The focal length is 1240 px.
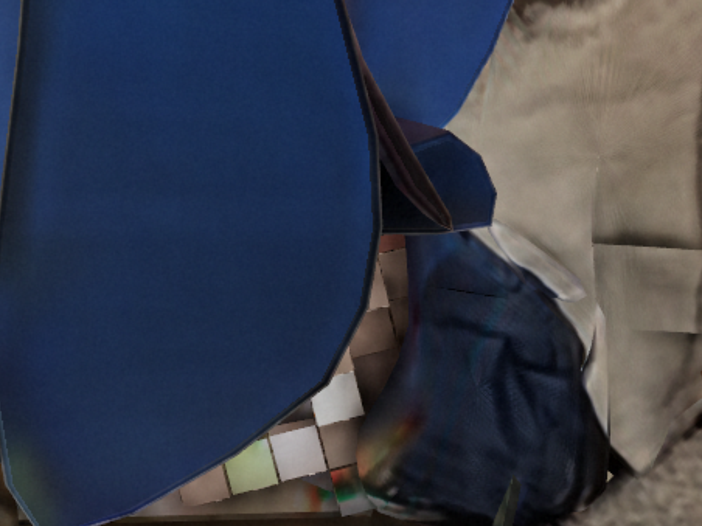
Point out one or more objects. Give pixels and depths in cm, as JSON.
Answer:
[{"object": "blue tape dispenser", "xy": [156, 221], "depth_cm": 9.1}, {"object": "navy cloth", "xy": [472, 334], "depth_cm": 55.8}]

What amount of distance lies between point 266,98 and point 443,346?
477 millimetres

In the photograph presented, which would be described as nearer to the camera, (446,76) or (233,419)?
(233,419)

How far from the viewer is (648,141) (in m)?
0.563

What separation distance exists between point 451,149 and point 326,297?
2.4 centimetres

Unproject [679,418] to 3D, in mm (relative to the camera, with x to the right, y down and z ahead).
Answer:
(141, 66, 558)

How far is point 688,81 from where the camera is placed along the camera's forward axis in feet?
1.813

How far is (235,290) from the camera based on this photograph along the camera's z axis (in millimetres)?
92

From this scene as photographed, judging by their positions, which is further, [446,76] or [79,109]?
[446,76]

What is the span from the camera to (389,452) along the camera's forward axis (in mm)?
581

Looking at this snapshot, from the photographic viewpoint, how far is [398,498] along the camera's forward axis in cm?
60.0

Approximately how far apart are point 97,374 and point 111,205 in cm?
1.3

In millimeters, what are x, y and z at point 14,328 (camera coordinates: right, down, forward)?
(-25, 5, 91)

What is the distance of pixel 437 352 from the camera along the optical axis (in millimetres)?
561

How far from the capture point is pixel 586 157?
1.828 ft

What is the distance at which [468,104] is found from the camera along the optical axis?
20.56 inches

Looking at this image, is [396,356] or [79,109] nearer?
[79,109]
